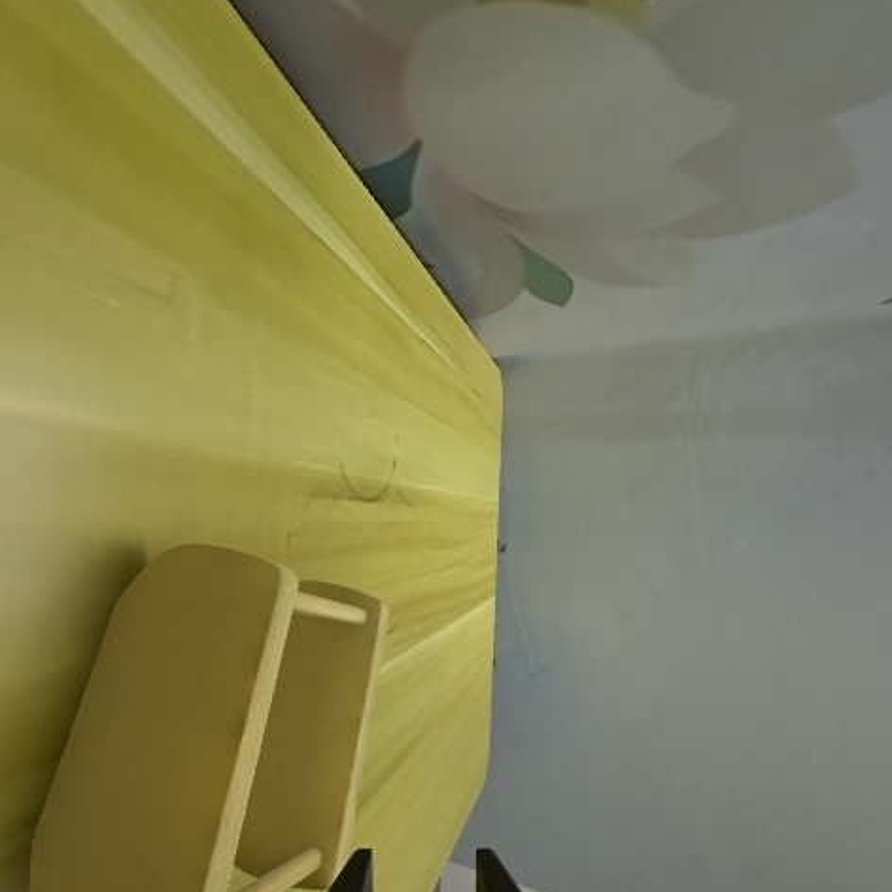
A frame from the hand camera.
The along-axis distance from the fingertips to the point at (522, 159) works out to 8.7 inches.
Taken left-right from the claw, the light wooden coaster holder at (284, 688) is located 2.3 inches to the left.
The light wooden coaster holder has a depth from the camera of 7.7 inches.
The horizontal offset in the image from the tool tip to the point at (552, 252) is 4.2 inches to the right.
Measured against the claw, the point at (274, 594) lies left.
The left/right gap between the gripper fingers and the point at (522, 159) measures 2.4 inches to the right.
